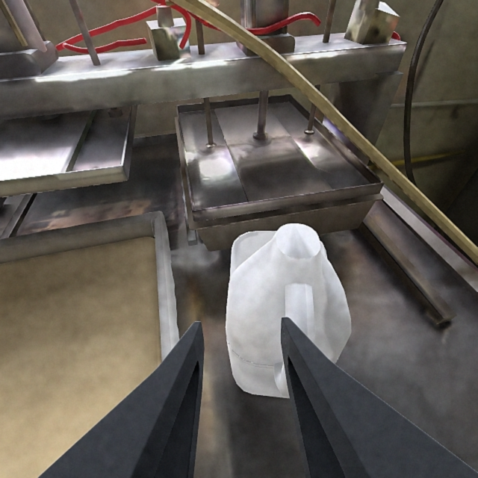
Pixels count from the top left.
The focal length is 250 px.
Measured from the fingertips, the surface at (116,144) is 16.8 in away.
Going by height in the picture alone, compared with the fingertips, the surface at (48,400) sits lower.
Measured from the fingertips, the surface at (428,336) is 16.5 in away.
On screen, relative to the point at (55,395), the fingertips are higher.
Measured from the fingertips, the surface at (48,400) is 11.9 in away.
